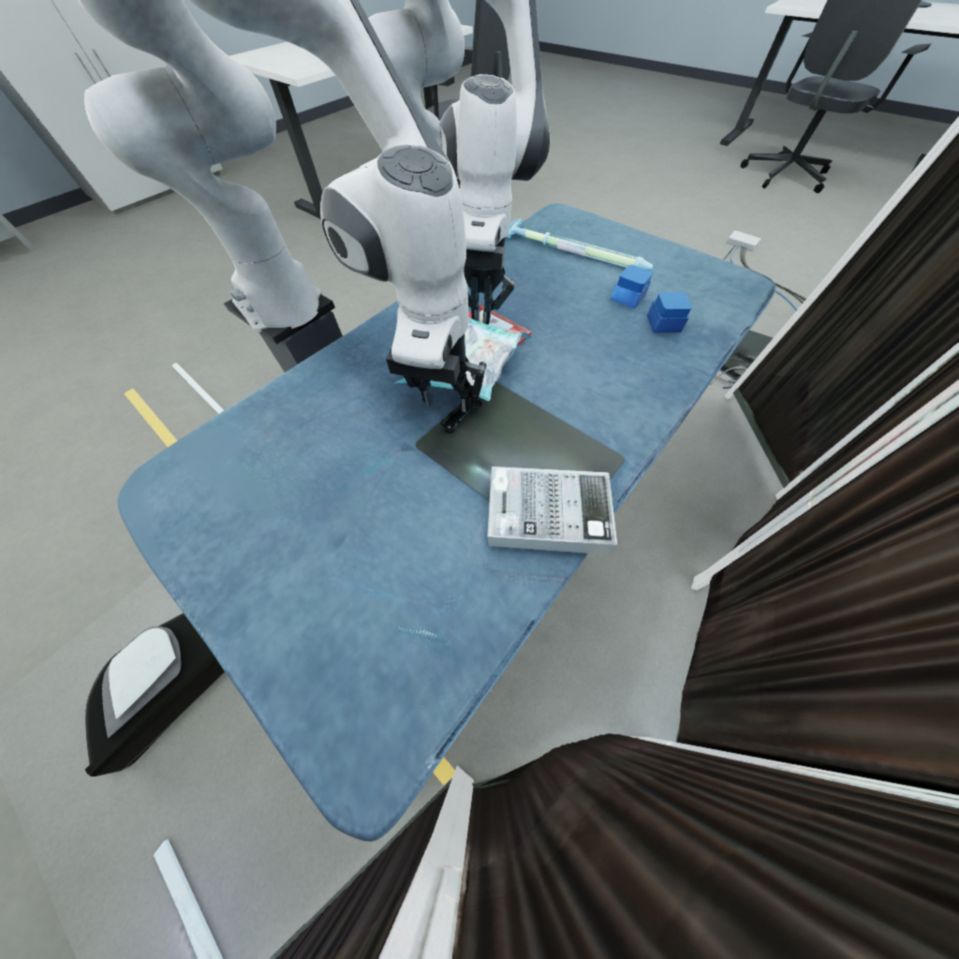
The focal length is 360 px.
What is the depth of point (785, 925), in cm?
19.0
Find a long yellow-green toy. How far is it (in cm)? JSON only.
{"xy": [597, 252], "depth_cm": 93.9}
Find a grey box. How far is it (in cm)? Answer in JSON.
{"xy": [585, 527], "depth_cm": 52.5}
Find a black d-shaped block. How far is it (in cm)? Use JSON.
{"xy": [144, 722], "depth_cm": 96.7}
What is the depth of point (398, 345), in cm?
43.1
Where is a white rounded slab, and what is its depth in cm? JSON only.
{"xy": [124, 692], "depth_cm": 95.0}
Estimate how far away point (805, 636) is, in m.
0.567
